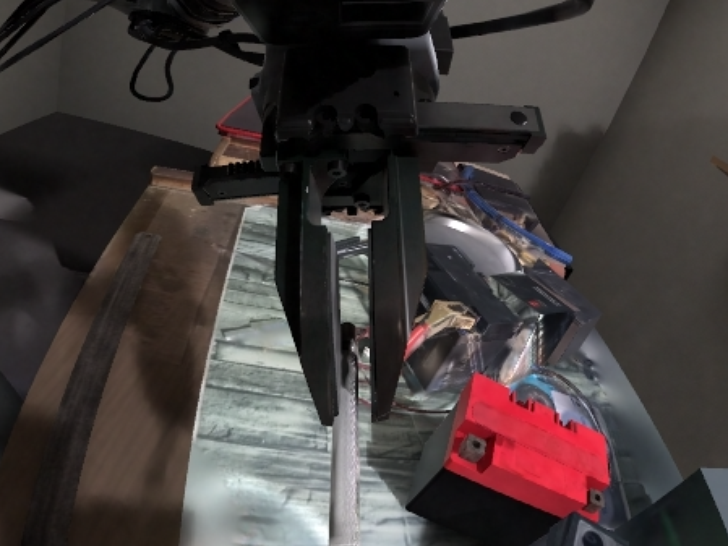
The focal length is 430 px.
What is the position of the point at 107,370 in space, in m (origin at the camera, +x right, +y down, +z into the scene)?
(-0.189, 0.067, 0.270)

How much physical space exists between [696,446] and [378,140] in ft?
4.055

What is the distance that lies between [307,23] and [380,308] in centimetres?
7.1

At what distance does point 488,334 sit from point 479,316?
0.027 m

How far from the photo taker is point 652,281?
130.2 cm

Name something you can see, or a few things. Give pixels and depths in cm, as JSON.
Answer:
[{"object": "white syringe", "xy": [344, 537], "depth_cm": 7.9}, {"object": "red-handled clamp", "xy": [456, 313], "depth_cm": 29.8}, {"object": "blue hose", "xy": [550, 253], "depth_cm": 55.0}, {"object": "red battery", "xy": [508, 482], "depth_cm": 21.4}]

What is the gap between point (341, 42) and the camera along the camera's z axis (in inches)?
4.55

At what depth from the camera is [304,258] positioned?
0.358 ft

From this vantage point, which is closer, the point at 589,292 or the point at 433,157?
the point at 433,157

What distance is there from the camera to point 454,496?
23.6cm

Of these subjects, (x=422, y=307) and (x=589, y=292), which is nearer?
(x=422, y=307)

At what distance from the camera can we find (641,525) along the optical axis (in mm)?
251

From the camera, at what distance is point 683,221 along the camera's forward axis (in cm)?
121.7

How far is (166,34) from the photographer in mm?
256

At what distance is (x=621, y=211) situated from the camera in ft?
5.438

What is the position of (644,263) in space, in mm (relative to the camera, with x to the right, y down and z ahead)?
(1061, -63, 1385)

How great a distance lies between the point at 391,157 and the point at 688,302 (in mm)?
1403

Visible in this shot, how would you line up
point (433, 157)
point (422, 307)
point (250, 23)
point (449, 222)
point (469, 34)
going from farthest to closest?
point (449, 222)
point (422, 307)
point (469, 34)
point (433, 157)
point (250, 23)
